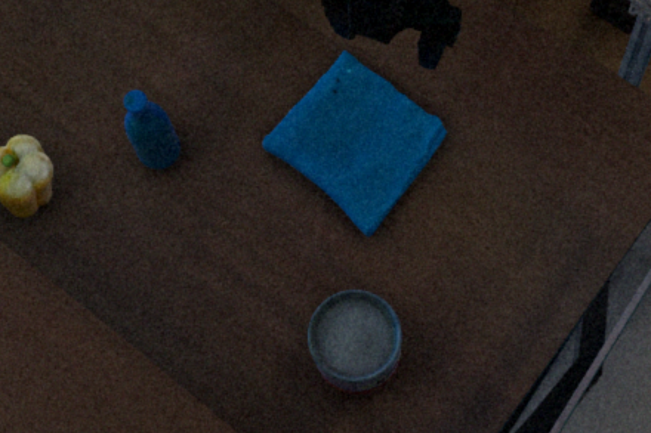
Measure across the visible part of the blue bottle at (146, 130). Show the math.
Actual size ≈ 3.4 cm
Edge pixels: (128, 139), (170, 119)
Size in pixels = sqrt((170 - 128)^2 + (139 - 119)^2) = 47 px
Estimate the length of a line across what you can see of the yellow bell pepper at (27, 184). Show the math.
Actual size ≈ 5.5 cm
Edge pixels: (3, 146), (41, 205)
Size in pixels = sqrt((41 - 3)^2 + (205 - 146)^2) = 70 px
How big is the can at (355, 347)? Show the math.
Actual size ≈ 7.7 cm
Edge pixels: (355, 289), (355, 394)
Size in pixels = 394 - 289 = 105 px
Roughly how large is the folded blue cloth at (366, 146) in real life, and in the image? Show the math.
Actual size ≈ 10.8 cm
Edge pixels: (306, 95), (411, 184)
Size in pixels = sqrt((411 - 306)^2 + (184 - 95)^2) = 138 px
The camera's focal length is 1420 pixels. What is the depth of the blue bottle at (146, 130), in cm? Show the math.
Depth = focal length * actual size / size in pixels = 1420 * 3.4 / 47 = 102.7 cm
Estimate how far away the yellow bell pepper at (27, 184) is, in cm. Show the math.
Depth = focal length * actual size / size in pixels = 1420 * 5.5 / 70 = 111.6 cm
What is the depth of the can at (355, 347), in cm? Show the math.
Depth = focal length * actual size / size in pixels = 1420 * 7.7 / 105 = 104.1 cm
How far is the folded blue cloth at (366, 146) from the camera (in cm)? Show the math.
Depth = focal length * actual size / size in pixels = 1420 * 10.8 / 138 = 111.1 cm
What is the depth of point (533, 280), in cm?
105.7
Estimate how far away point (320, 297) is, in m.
1.067
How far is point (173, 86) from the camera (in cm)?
114.7
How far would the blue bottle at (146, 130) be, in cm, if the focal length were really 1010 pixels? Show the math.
Depth = focal length * actual size / size in pixels = 1010 * 3.4 / 47 = 73.1 cm
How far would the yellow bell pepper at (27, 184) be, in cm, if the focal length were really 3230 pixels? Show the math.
Depth = focal length * actual size / size in pixels = 3230 * 5.5 / 70 = 253.8 cm
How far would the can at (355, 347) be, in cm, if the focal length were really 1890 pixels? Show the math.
Depth = focal length * actual size / size in pixels = 1890 * 7.7 / 105 = 138.6 cm
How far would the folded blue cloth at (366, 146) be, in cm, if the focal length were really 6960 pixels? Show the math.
Depth = focal length * actual size / size in pixels = 6960 * 10.8 / 138 = 544.7 cm
